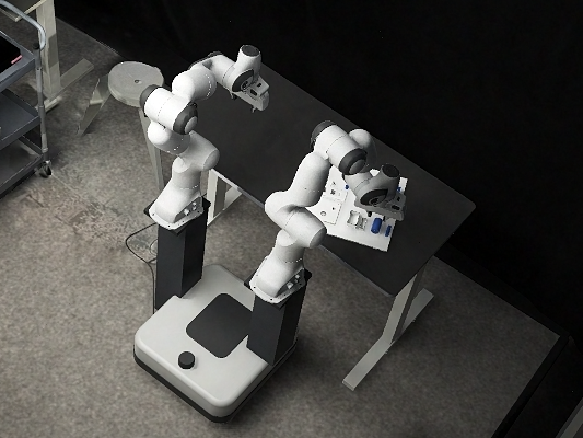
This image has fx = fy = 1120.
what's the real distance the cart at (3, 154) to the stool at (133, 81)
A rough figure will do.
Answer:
About 0.7m.
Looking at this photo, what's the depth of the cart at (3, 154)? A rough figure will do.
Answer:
Its depth is about 5.3m.
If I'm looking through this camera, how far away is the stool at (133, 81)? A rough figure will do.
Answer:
Its depth is about 5.2m.
